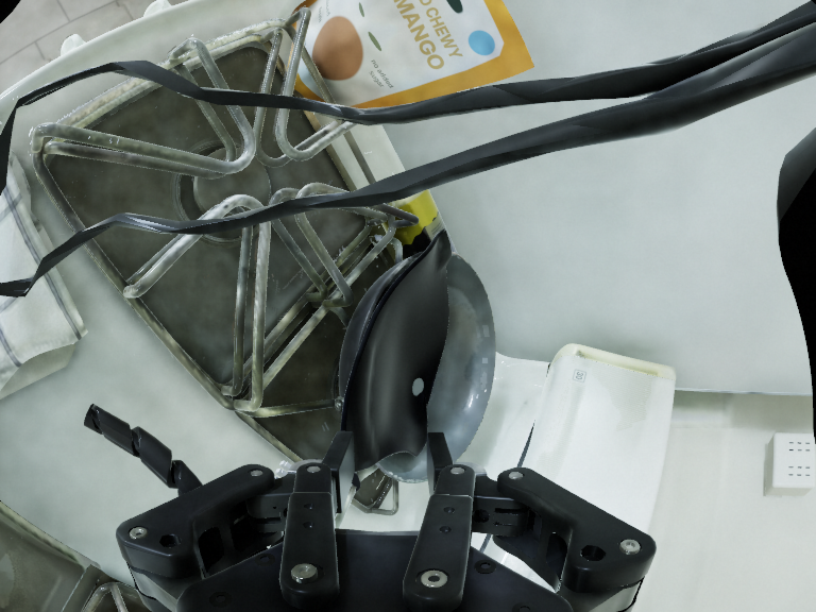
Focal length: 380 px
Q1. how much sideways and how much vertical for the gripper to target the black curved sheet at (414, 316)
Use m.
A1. right 0.013m, up 0.050m

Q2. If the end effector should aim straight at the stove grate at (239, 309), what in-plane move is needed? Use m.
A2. left 0.100m, up 0.060m

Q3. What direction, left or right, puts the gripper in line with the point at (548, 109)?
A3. right

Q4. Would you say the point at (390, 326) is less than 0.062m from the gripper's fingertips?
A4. no

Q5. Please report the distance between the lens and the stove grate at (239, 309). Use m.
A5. 0.227m

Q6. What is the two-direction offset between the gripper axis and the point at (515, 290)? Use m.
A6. right 0.151m, up 0.071m

